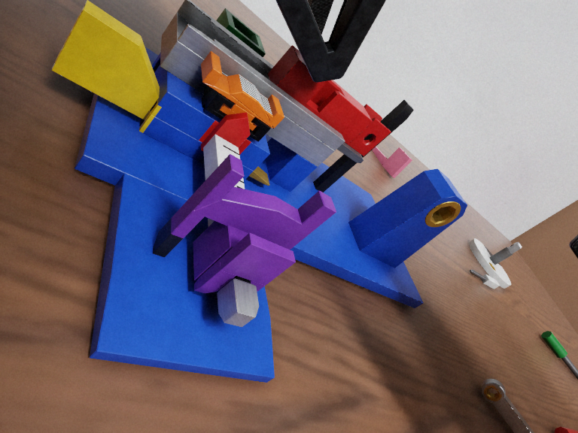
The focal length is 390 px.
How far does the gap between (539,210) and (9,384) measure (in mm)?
1092

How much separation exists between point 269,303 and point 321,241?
0.221ft

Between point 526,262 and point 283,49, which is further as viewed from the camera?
point 526,262

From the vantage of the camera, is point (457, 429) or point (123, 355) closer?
point (123, 355)

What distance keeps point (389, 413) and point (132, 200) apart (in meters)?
0.162

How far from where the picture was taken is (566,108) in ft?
2.477

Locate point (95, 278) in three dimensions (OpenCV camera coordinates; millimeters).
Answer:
(-65, 21, 133)

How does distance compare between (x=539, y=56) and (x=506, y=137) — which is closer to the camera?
(x=539, y=56)

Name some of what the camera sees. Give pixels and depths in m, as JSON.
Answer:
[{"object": "yellow angular block", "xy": [129, 83], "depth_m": 0.170}, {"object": "white disc", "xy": [490, 259], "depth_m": 0.602}, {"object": "purple pronged bracket", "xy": [268, 255], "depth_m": 0.130}, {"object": "orange ribbed block", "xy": [227, 88], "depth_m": 0.181}, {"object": "pink block", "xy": [388, 164], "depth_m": 0.524}]

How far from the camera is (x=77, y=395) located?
0.107m

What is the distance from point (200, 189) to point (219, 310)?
0.041 m

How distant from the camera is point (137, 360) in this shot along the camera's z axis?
4.73 inches

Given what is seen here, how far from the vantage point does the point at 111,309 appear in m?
0.120

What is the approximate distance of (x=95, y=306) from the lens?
12.7 cm

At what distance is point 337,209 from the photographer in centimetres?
29.4

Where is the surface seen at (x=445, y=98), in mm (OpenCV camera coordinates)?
(280, -211, 704)

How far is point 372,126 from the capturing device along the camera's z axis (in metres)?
0.240

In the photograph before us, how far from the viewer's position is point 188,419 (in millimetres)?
125
